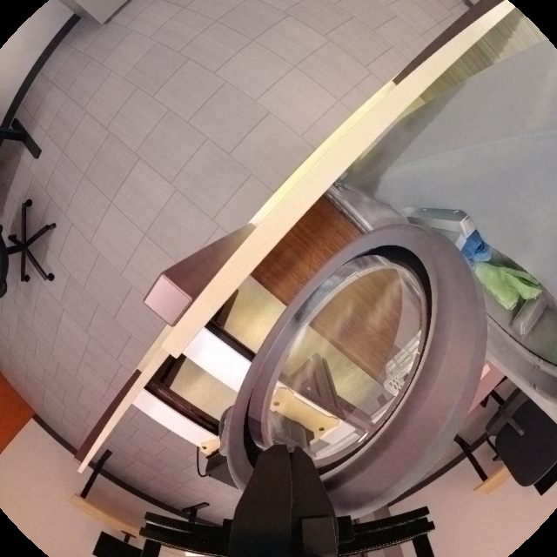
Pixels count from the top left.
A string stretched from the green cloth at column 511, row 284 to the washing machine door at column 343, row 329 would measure 25.4 centimeters.
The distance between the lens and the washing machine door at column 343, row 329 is 18.5 centimeters.
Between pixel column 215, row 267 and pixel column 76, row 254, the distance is 167.0 centimeters.
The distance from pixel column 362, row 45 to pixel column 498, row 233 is 159.1 centimeters.
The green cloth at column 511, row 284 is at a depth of 22.0 centimeters.
